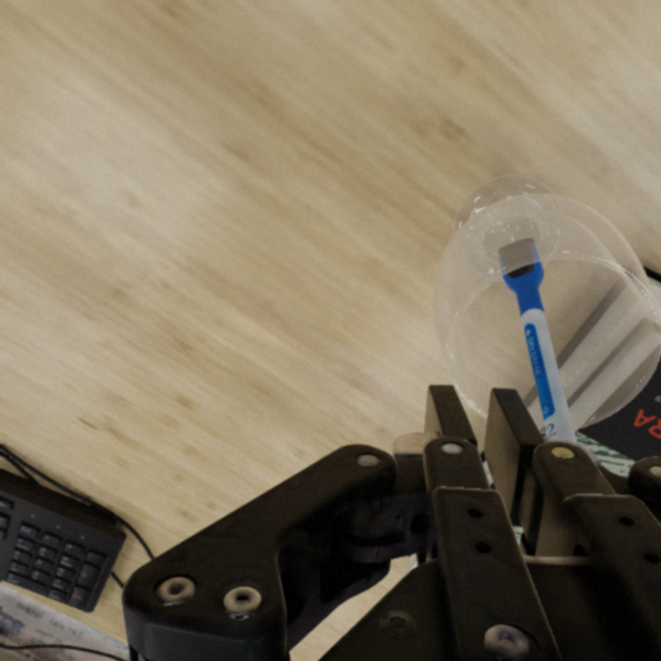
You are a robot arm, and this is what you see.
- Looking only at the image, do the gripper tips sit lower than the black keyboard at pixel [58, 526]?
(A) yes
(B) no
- B
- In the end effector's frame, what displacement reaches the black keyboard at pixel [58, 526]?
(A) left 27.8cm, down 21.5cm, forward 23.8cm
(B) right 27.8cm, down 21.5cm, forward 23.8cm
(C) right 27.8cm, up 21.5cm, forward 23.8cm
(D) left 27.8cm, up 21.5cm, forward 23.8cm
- A
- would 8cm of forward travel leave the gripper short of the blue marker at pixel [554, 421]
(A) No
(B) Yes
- A
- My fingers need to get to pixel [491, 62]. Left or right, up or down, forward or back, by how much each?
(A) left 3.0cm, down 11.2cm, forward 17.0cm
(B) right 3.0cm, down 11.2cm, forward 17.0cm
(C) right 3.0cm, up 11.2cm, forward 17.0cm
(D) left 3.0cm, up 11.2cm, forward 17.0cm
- C
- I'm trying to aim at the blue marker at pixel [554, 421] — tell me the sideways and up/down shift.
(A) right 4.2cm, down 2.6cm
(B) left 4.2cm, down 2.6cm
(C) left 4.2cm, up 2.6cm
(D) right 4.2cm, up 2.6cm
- A
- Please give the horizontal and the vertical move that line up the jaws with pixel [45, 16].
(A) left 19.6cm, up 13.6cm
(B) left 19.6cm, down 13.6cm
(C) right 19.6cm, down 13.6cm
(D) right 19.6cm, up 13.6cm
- A
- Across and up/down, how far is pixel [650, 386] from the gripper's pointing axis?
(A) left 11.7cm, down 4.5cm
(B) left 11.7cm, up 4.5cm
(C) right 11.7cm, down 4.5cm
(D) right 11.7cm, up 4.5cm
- C
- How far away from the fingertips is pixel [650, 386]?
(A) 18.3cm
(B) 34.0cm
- A
